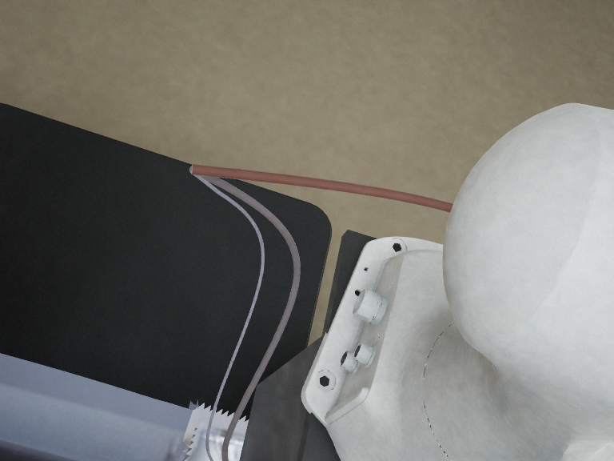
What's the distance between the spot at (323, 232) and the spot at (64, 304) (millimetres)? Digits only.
437
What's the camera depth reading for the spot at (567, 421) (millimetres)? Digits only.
271
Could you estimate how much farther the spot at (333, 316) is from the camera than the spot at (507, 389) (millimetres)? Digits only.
272
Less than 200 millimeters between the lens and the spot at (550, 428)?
No
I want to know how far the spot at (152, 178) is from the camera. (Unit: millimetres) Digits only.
1191
